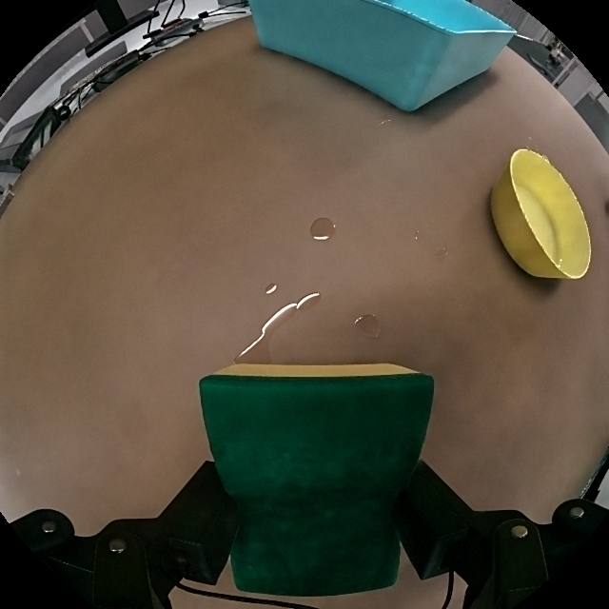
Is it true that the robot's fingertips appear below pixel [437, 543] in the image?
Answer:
no
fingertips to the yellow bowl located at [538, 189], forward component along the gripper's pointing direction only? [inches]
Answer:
1.8 inches
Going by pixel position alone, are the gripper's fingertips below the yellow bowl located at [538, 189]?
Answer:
yes
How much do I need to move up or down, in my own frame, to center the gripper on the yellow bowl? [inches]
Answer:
7.8 inches up
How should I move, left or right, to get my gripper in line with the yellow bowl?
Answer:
right
